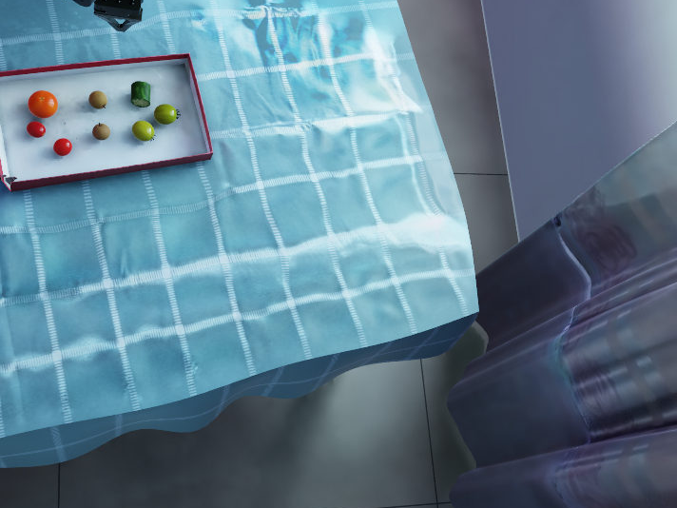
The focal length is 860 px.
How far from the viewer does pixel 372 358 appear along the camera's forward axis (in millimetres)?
1477

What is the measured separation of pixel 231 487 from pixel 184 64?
0.89 m

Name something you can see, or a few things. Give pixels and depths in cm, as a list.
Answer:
- orange tangerine (37, 101): 130.2 cm

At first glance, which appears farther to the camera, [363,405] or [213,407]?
[363,405]

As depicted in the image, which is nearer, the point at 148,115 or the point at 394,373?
the point at 148,115

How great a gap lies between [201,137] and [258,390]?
1.411 ft

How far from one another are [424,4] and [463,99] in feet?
0.97

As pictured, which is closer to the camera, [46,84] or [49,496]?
[46,84]

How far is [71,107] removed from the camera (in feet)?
4.43

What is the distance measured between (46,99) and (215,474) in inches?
34.72

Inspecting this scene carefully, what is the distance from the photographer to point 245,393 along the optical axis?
4.744ft

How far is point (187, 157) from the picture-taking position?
1.34 meters

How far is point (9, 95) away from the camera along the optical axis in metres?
1.33

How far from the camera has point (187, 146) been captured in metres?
1.38

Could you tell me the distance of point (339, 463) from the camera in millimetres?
1884

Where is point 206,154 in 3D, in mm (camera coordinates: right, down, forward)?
(-207, -156, 1351)

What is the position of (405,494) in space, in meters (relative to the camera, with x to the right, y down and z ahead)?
(0.148, 0.530, 1.899)

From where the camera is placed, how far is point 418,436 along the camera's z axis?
194.9 cm
